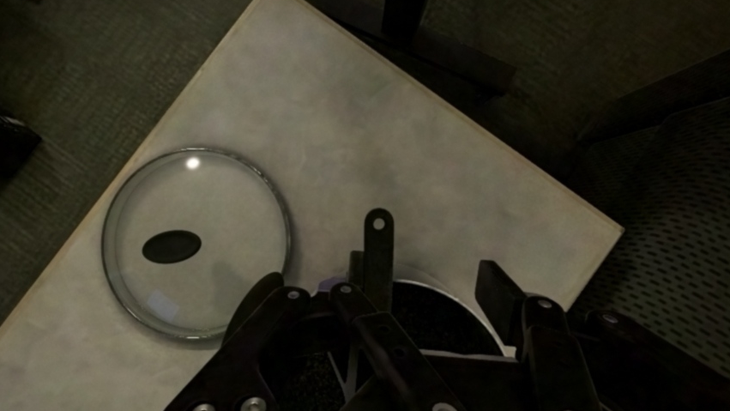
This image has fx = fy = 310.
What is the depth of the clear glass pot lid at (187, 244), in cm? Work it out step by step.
Physical span ≈ 23.4 cm
Endpoints: (122, 307), (261, 173)
Span in the image = sqrt((261 - 122)^2 + (307 - 173)^2) = 193 px
Depth = focal length * physical span / span in the image = 310 * 23.4 / 193 = 37.6 cm
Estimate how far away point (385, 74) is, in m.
0.407
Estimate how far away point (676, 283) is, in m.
0.398
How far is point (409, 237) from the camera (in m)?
0.395
